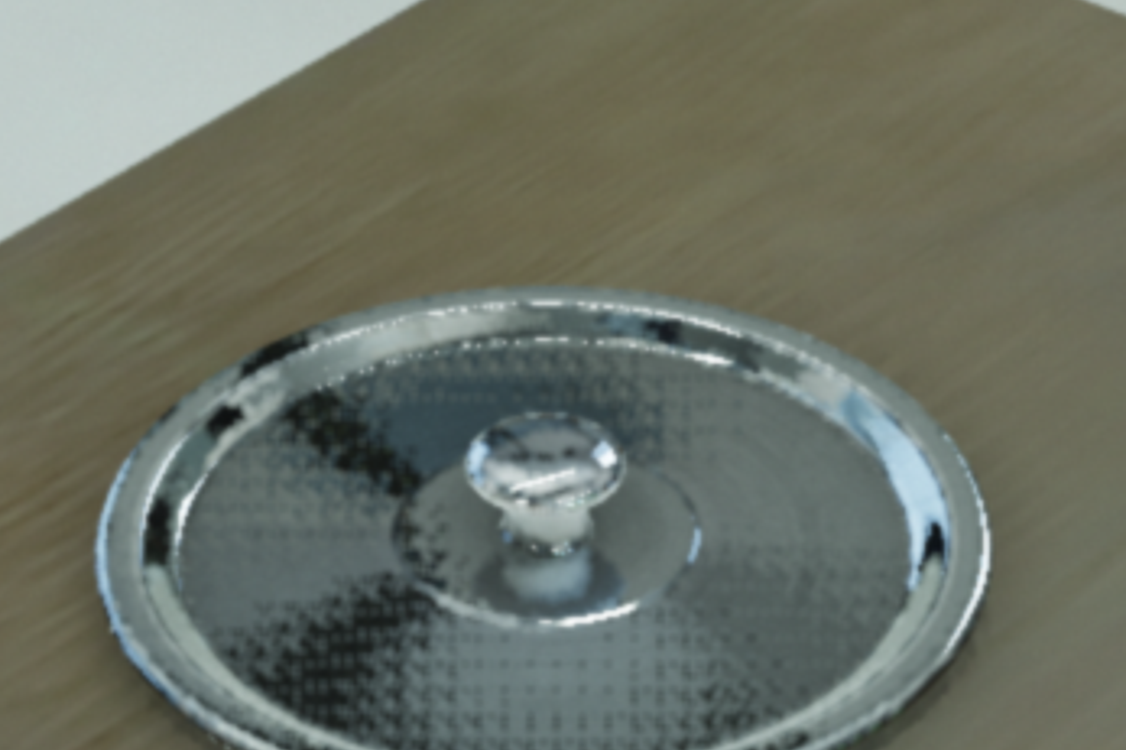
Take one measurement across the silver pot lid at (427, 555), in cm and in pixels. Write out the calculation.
Real span ≈ 9.8 cm
Endpoints: (94, 555), (992, 555)
Span in the image = 992 - 94 = 898 px
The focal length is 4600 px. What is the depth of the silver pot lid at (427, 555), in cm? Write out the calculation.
Distance from the camera = focal length * real span / span in the image = 4600 * 9.8 / 898 = 50.2 cm
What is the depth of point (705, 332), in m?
0.54
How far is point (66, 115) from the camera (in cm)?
196.8
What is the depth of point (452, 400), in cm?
52.8
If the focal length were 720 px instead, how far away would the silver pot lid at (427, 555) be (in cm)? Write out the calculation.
Distance from the camera = focal length * real span / span in the image = 720 * 9.8 / 898 = 7.9 cm
